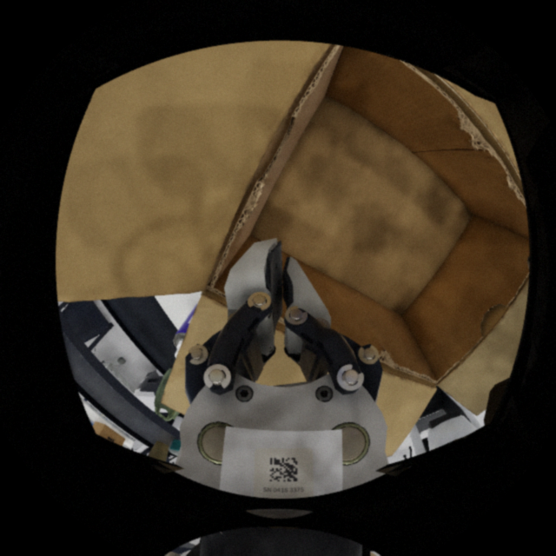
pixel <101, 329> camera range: 52.5 in
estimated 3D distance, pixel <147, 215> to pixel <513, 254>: 14.5 in
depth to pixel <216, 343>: 2.8 in
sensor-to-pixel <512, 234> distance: 6.3 in
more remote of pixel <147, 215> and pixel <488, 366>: pixel <488, 366>
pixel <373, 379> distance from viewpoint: 2.8 in
